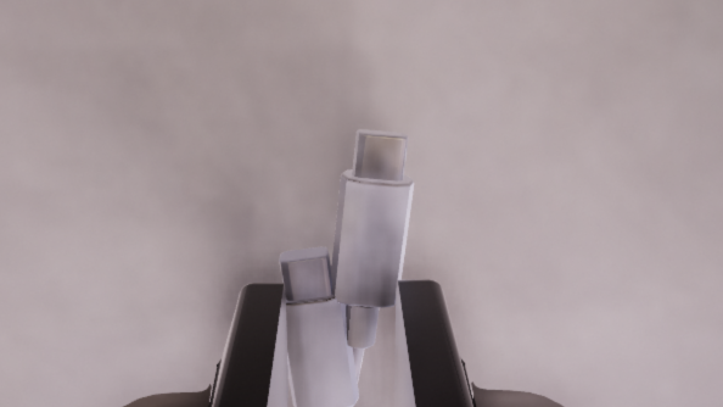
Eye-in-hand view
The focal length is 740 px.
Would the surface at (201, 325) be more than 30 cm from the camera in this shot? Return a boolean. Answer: False
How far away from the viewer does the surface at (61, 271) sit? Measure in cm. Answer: 12.2 cm, roughly.
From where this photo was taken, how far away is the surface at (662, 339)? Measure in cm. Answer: Depth: 13.1 cm.
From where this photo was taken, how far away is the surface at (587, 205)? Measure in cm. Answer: Maybe 12.2 cm.
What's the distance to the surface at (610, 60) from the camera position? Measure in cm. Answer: Looks like 11.4 cm.
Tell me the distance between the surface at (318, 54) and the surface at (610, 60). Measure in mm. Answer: I'd say 45 mm.
